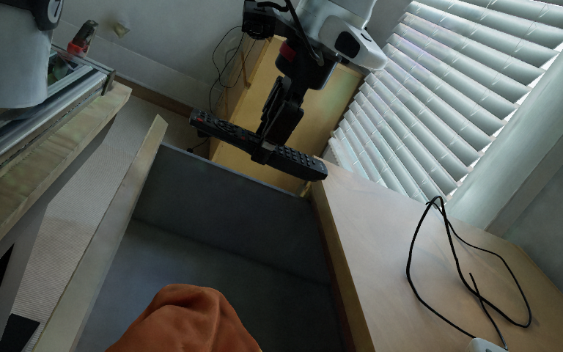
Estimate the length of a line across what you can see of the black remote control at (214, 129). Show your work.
True size: about 9.5 cm
Opposite edges: (189, 119), (255, 147)
Size in pixels = sqrt((255 - 189)^2 + (147 - 119)^2) = 72 px
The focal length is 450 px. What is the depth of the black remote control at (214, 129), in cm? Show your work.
Depth = focal length * true size / size in pixels = 450 * 9.5 / 72 = 59.4 cm
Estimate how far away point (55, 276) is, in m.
1.282
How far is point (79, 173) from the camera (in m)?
1.745
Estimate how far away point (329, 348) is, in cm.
75.1
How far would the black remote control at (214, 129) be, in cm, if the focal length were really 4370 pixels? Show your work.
Depth = focal length * true size / size in pixels = 4370 * 9.5 / 72 = 576.6 cm
